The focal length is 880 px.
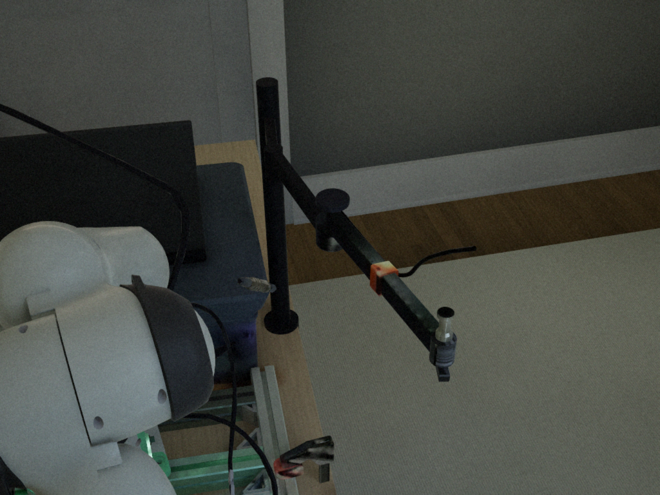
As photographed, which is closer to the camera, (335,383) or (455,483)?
(455,483)

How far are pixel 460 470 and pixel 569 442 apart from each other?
0.299 metres

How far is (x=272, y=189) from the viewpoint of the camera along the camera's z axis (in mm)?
1343

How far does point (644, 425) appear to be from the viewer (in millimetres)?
2265

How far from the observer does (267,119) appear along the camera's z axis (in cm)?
126.8

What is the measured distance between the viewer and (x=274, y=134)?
1.232 meters

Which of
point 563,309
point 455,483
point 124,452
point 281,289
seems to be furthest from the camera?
point 563,309

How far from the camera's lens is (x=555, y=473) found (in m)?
2.141

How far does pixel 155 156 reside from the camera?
121.3 centimetres

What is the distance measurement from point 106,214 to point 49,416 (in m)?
0.673

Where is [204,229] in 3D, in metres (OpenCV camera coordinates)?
(-0.204, -0.030, 1.433)

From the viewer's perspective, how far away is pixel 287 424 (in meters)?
1.333

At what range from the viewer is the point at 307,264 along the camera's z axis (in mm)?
2858

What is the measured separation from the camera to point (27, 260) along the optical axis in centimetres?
69.5

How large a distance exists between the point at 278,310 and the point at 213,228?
0.588 feet

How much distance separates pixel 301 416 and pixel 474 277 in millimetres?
1530

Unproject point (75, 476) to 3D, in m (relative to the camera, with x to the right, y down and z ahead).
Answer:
(-0.188, 0.169, 0.649)

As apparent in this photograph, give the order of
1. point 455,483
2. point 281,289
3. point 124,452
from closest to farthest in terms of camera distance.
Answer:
1. point 124,452
2. point 281,289
3. point 455,483

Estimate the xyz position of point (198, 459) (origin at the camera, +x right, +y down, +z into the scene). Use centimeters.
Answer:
(-18.4, 29.7, 123.2)

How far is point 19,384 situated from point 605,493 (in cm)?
177.5

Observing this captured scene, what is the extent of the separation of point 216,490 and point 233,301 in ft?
0.881

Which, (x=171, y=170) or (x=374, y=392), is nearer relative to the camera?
(x=171, y=170)

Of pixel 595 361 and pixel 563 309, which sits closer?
pixel 595 361
